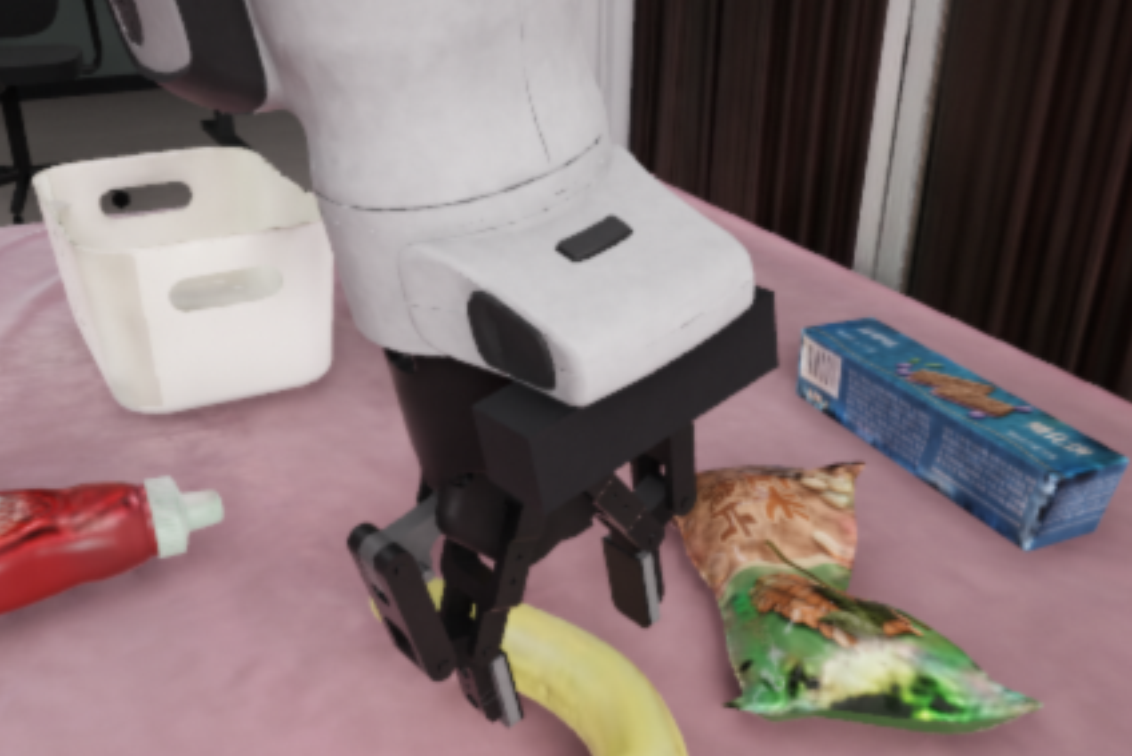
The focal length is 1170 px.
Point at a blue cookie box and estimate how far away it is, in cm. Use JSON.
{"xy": [1018, 468], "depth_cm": 57.1}
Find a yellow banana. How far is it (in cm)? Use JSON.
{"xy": [610, 714], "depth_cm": 42.5}
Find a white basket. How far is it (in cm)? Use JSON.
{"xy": [204, 319], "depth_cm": 70.6}
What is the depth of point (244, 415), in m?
0.730
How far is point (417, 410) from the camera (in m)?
0.365
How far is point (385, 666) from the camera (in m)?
0.503
